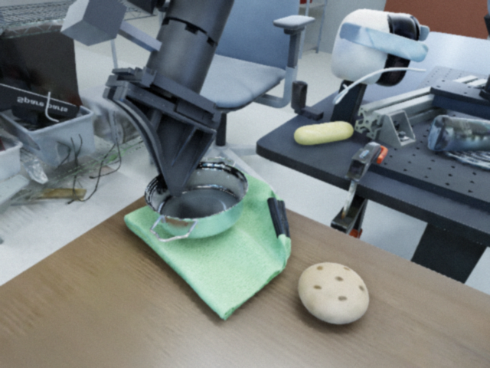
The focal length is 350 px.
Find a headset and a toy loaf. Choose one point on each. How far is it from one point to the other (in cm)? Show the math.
Headset: pixel (364, 30), depth ≈ 48.1 cm
Toy loaf: pixel (337, 133), depth ≈ 52.5 cm
Gap in the image plane ≈ 13.7 cm
Depth gap = 52.5 - 48.1 = 4.4 cm
Total distance = sqrt(gap in the image plane^2 + depth gap^2) = sqrt(13.7^2 + 4.4^2) = 14.4 cm
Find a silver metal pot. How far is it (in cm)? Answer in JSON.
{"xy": [210, 192], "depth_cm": 38.2}
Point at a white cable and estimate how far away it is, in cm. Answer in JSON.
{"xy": [334, 101], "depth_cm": 44.1}
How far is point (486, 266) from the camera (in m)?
1.34
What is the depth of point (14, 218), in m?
1.39
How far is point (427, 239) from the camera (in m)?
0.50
